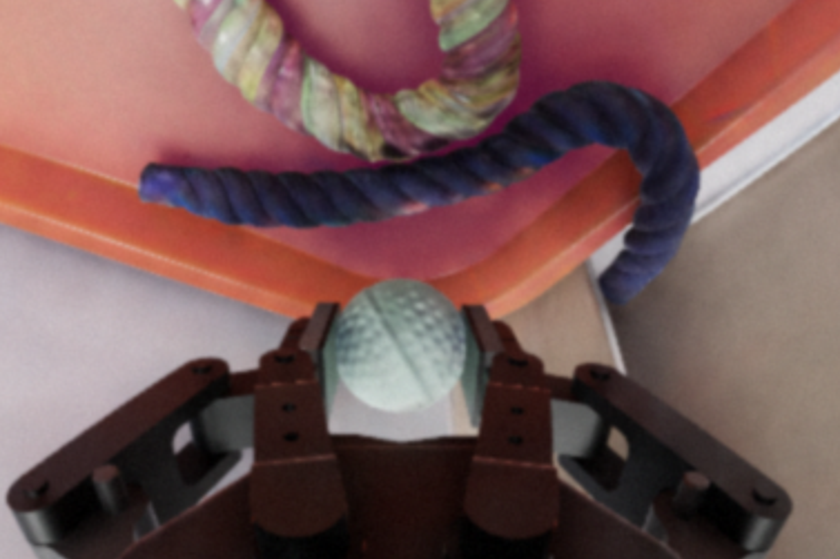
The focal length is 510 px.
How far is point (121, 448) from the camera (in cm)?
7.9
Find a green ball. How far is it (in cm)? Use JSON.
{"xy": [384, 366], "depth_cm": 13.3}
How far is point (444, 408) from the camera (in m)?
0.213
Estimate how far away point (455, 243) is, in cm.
17.5
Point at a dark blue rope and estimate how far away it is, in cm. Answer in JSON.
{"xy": [264, 197], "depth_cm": 13.6}
